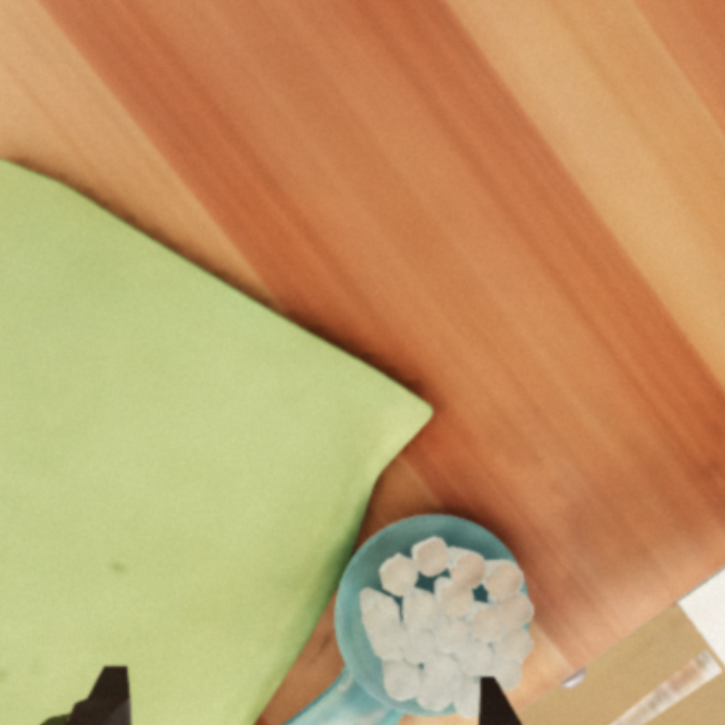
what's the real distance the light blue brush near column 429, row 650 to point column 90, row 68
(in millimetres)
about 126 mm
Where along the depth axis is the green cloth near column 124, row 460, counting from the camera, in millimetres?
about 219 mm
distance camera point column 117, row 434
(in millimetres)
about 217 mm
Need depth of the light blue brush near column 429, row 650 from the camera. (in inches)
about 8.3 in
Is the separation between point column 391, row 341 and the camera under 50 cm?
yes
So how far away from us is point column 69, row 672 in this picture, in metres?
about 0.228 m
